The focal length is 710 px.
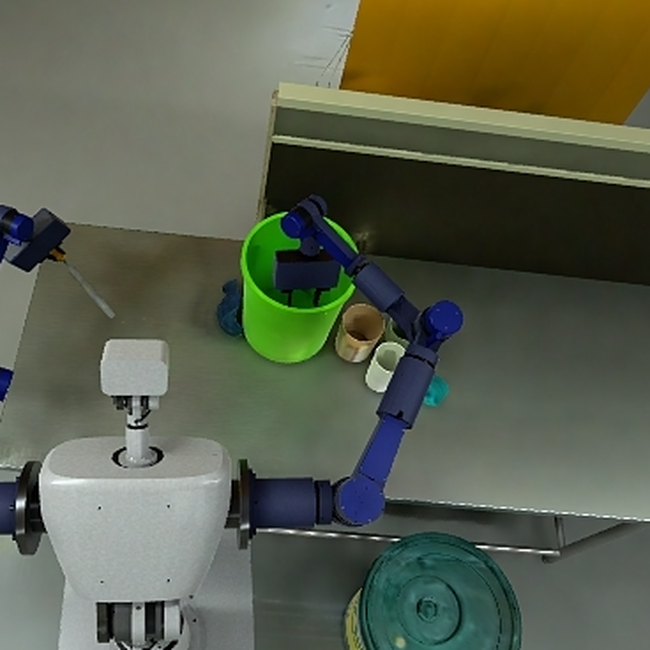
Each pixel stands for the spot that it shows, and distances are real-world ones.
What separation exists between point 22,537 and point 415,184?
4.113ft

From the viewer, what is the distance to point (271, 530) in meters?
2.38

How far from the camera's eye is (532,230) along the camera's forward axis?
2.03 metres

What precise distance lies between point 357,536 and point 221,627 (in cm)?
58.6

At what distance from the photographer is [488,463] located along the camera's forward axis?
1.89 meters

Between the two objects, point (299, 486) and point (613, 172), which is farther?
point (613, 172)

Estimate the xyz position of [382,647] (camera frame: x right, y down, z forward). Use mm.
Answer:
(152, 863, 1893)

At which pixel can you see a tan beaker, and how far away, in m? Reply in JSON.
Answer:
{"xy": [359, 329], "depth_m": 1.993}

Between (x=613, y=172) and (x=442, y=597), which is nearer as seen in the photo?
(x=613, y=172)

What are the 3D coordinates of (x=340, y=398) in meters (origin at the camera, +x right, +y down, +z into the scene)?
(0.039, 0.197, 1.904)

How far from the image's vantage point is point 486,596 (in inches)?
78.78

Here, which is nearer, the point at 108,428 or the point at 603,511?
the point at 108,428

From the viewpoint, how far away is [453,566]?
202.4 cm

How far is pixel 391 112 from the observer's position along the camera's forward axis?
1.64 meters

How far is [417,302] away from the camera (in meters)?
2.09

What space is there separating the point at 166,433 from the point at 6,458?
0.39m

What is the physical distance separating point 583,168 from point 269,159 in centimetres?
78.3

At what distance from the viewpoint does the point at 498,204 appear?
1928 millimetres
